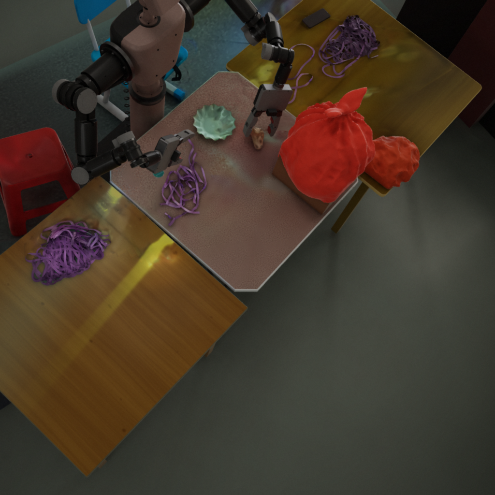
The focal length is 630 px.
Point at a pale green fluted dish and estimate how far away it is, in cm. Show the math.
Pixel: (212, 123)
Edges: (193, 123), (233, 120)
Size in pixels = √((233 - 193)² + (123 - 120)²) = 40 px
Actual size ≈ 18.6 cm
Distance from the camera = focal length · actual size / size in pixels = 630 · 18.6 / 40 = 292.9 cm
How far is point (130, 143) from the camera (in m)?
2.226
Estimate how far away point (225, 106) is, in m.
2.900
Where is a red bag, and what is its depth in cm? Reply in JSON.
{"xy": [386, 171], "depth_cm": 284.6}
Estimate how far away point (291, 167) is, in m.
2.571
